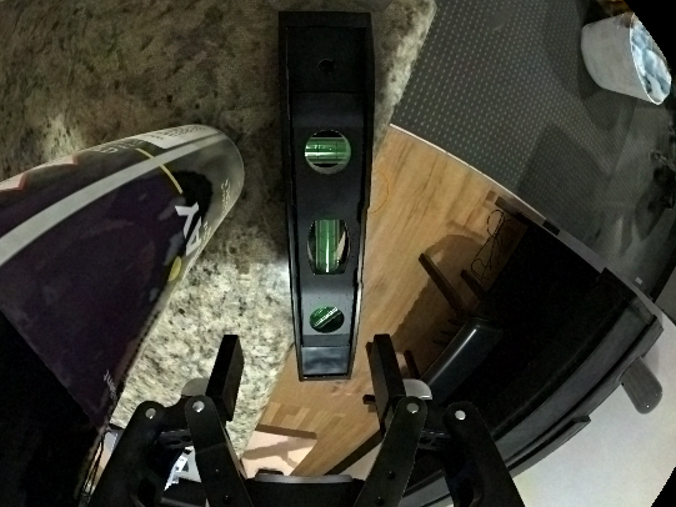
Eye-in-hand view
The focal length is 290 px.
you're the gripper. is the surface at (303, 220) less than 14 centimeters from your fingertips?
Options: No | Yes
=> Yes
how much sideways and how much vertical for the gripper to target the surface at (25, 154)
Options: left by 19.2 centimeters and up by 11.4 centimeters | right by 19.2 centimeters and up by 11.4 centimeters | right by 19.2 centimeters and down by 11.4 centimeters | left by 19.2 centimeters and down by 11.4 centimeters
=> left by 19.2 centimeters and up by 11.4 centimeters
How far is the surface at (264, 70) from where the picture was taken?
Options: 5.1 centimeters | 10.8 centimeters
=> 10.8 centimeters
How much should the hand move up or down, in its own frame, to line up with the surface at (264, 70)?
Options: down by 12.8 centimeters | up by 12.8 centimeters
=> up by 12.8 centimeters
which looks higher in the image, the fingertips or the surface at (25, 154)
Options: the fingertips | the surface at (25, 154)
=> the surface at (25, 154)
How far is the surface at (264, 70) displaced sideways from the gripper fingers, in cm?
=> left by 1.9 centimeters
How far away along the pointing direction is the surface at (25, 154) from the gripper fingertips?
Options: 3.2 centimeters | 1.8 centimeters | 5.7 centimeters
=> 3.2 centimeters
